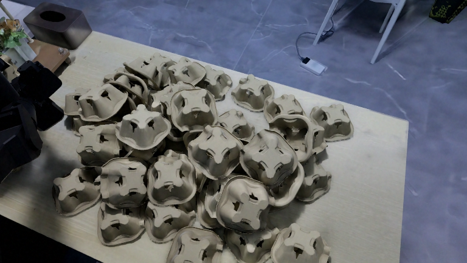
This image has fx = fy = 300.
Before the grasp: does the pulp cup carrier at (211, 168) fit within a 60 mm grip aperture?
Answer: no
What's the distance to the pulp cup carrier at (211, 168) from the camera position?
Answer: 605 mm
Give the 3D distance separating the beige pulp cup carrier at (98, 113) and the pulp cup carrier at (211, 168).
Answer: 299 mm
